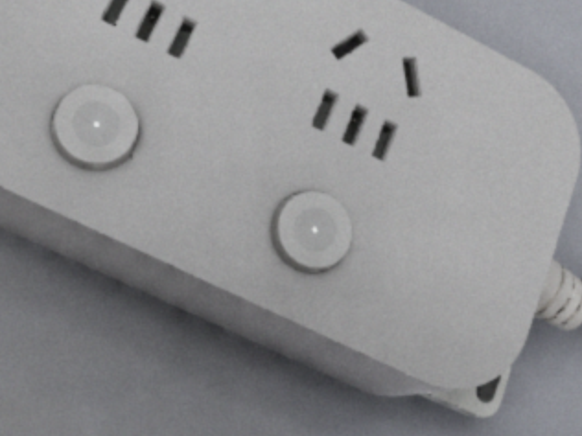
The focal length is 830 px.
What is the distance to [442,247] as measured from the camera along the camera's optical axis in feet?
0.511

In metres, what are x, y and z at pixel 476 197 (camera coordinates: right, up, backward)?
(0.035, 0.004, -0.160)

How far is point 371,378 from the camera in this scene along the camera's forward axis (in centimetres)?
16.2

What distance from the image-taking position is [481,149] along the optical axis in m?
0.162

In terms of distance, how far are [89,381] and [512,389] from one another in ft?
0.307

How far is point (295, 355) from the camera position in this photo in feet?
0.555

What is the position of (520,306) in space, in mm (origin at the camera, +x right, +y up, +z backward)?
(43, -17, -158)

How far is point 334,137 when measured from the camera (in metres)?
0.153

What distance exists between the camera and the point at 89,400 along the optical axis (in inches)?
6.33

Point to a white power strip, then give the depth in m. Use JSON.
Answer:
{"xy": [372, 131], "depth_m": 0.155}

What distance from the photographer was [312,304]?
0.146 meters

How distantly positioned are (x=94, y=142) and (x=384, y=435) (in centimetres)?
8.9

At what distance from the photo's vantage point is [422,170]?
157 millimetres
